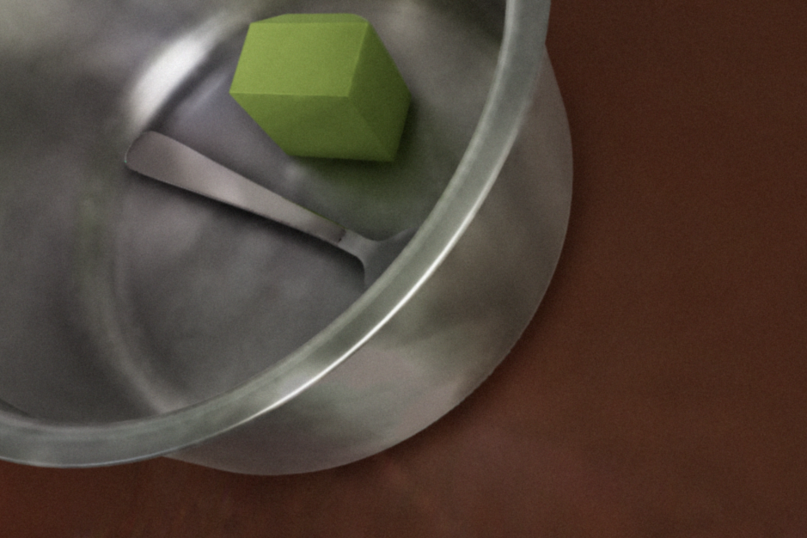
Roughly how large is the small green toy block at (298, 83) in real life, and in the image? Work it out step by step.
Real size ≈ 4.5 cm
Endpoints: (233, 79), (409, 90)
Size in the image = √((409 - 233)² + (90 - 79)²) = 176 px
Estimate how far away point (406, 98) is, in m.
0.234
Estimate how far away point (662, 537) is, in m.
0.188
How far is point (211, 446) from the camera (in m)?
0.171
